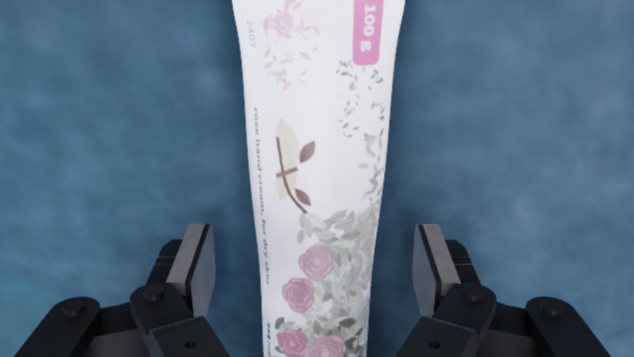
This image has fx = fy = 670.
Nearest to the fingers out of the surface at (622, 264) and the surface at (184, 206)?
Answer:
That's the surface at (184, 206).
Distance and direction, both horizontal and vertical, from the gripper's aim to the surface at (393, 316)? (in centimeters) No need to be exact.
Answer:
It needs 3 centimeters right and 5 centimeters down.
How far is the surface at (393, 316) in front of your fingers, counting only the gripper's forward direction? (in centimeters) No need to be exact.
Answer:
Roughly 3 centimeters ahead of the tips.
